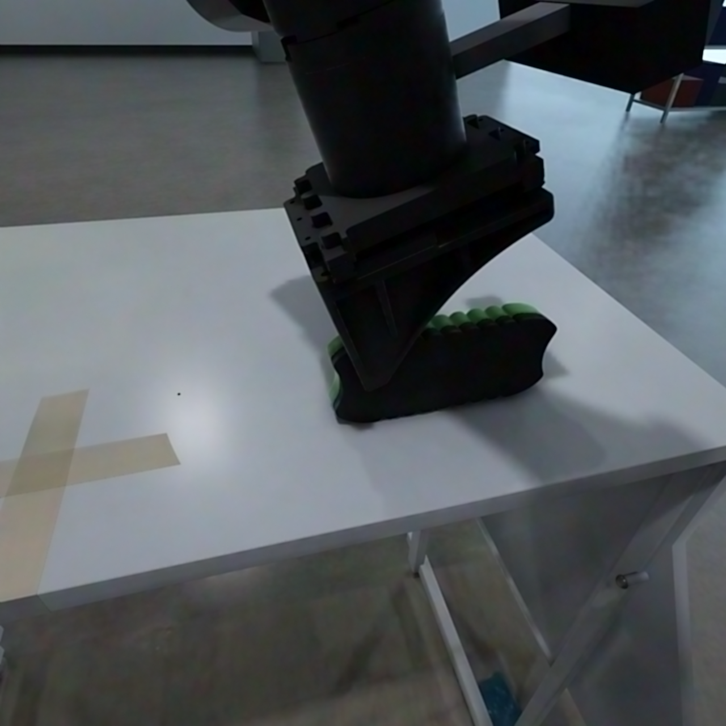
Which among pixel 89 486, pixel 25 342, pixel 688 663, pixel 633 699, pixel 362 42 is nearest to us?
pixel 362 42

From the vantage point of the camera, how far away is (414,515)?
23.3 cm

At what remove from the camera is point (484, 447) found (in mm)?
265

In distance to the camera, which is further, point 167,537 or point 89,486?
point 89,486

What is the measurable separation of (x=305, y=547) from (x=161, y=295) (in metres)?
0.242

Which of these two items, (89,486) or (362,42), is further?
(89,486)

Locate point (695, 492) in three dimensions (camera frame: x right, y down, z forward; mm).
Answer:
(223, 87, 329)

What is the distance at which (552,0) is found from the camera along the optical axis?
0.184 m

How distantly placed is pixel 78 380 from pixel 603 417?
0.314 meters

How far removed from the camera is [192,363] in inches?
12.40

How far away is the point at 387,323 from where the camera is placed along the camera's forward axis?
0.753 feet

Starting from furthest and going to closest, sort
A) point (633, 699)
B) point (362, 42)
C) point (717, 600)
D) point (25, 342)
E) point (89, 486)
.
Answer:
point (717, 600) > point (633, 699) > point (25, 342) > point (89, 486) > point (362, 42)

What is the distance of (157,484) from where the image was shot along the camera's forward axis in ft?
0.791

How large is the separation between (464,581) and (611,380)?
785 mm

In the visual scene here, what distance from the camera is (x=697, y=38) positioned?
0.158 metres

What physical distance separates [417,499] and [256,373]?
13.2 centimetres

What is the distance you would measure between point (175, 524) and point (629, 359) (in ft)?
0.971

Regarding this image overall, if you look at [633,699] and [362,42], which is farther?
[633,699]

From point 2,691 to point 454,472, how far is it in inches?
38.37

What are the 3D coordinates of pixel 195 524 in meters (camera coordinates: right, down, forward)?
(-0.076, 0.074, 0.224)

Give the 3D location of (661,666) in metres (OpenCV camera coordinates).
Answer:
(0.240, 0.244, 0.395)

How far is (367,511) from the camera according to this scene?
0.762ft

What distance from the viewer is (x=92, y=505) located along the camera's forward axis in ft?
0.757
